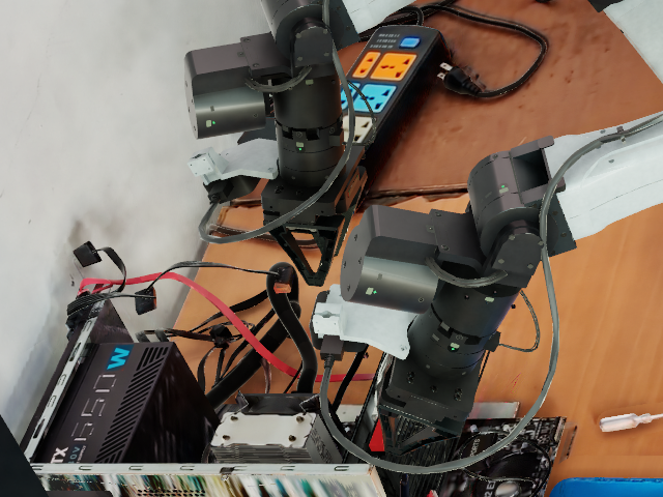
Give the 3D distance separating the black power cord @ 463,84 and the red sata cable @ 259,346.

0.40 metres

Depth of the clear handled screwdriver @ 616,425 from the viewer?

2.49 metres

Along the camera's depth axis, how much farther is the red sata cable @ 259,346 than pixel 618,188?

0.63 metres

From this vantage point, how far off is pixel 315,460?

2.44 metres

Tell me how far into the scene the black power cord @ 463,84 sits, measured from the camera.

2.89 metres

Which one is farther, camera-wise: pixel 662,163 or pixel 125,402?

Pixel 125,402

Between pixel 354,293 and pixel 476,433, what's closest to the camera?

Pixel 354,293

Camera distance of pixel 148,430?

2.50 metres

